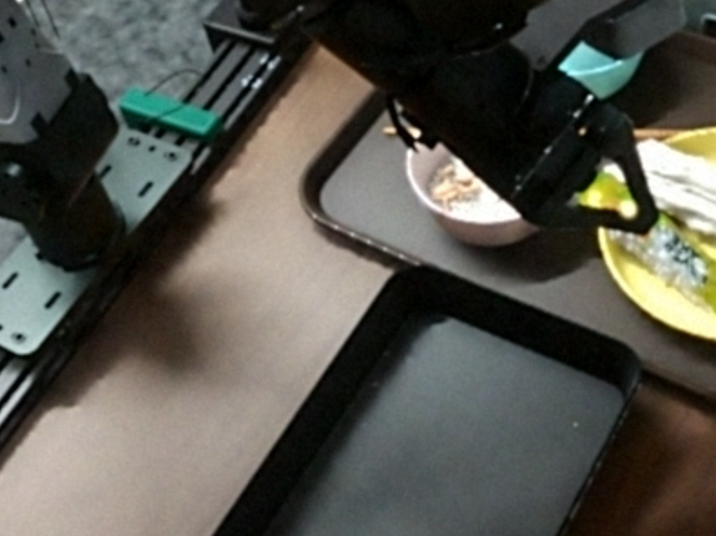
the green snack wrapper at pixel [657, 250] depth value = 777 millimetres
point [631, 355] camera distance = 712 millimetres
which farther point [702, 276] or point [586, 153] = point [702, 276]
